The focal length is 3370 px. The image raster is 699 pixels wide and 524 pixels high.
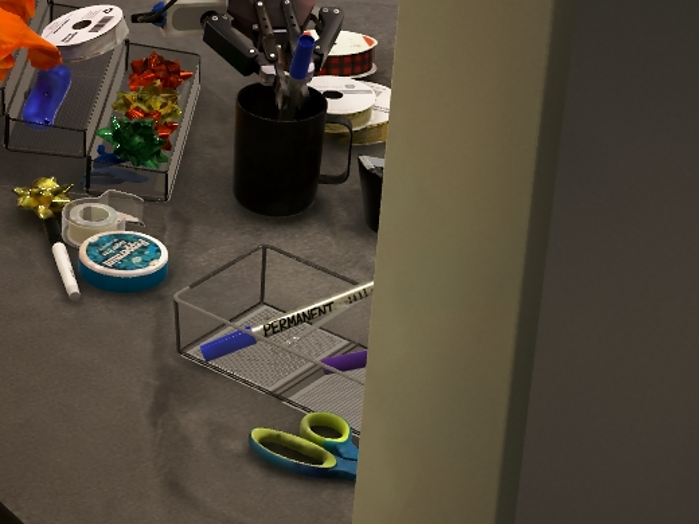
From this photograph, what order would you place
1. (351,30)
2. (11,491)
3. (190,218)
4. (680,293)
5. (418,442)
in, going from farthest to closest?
(351,30) → (190,218) → (11,491) → (418,442) → (680,293)

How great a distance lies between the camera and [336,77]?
3238 millimetres

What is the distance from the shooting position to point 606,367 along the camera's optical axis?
5.398 feet

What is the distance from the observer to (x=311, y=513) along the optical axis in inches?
104.26

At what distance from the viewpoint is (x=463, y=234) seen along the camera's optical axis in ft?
5.572

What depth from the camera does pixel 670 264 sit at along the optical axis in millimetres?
1585

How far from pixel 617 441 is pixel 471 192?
0.476 feet

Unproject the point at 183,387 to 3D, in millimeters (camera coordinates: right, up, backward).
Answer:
(-138, -105, -2800)

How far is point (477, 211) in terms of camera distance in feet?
5.521

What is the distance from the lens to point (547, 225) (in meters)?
1.659

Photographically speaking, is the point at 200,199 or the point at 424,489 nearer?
the point at 424,489

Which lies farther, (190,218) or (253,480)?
(190,218)

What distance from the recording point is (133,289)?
2928 millimetres

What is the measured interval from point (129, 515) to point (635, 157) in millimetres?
1112

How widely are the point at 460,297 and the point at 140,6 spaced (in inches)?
69.84

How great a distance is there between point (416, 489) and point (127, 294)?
1.164m

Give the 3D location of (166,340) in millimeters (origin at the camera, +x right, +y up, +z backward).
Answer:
(-156, -67, -2862)
